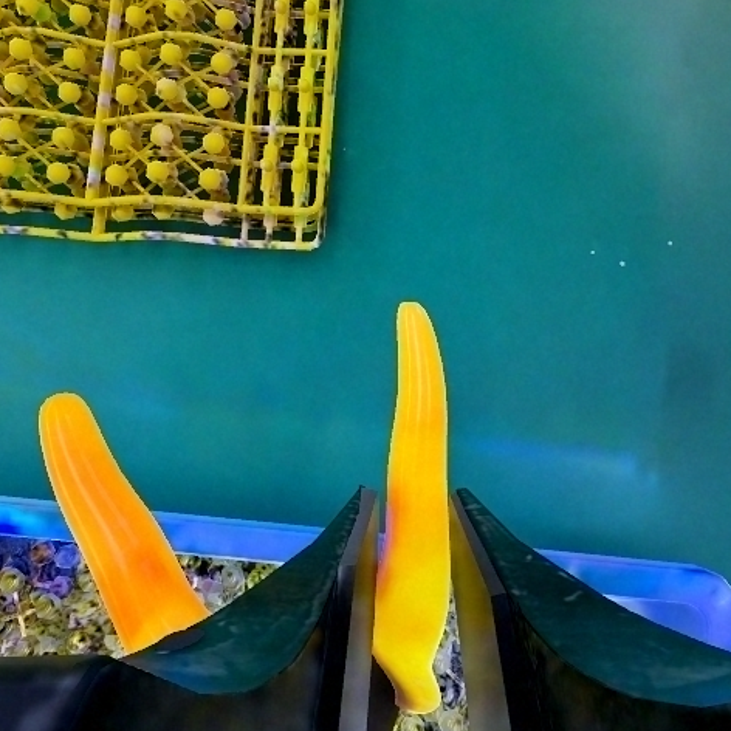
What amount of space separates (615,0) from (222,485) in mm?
299

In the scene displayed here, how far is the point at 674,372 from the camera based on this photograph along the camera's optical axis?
216 mm

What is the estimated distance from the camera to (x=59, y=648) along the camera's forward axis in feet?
0.709

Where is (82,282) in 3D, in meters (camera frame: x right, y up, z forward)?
(-0.132, 0.039, 0.245)

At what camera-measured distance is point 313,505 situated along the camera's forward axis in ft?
0.739

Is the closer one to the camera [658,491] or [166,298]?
[658,491]

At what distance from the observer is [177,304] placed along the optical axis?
240 mm

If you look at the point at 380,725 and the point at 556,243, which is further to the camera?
the point at 556,243

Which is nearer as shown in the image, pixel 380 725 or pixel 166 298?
pixel 380 725

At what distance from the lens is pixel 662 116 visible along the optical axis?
0.228 metres

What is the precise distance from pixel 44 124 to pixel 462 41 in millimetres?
209

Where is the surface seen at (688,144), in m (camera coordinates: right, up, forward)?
(0.153, 0.105, 0.225)

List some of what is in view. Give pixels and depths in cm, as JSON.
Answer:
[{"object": "plastic runner", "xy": [229, 242], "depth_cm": 21.9}, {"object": "yellow handled cutting pliers", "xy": [417, 579], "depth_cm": 11.4}]

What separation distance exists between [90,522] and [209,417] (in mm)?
114

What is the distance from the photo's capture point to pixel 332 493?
22.5cm

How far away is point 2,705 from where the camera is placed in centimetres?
1.7

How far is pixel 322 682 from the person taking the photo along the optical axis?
0.065 meters

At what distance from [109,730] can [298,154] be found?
8.74 inches
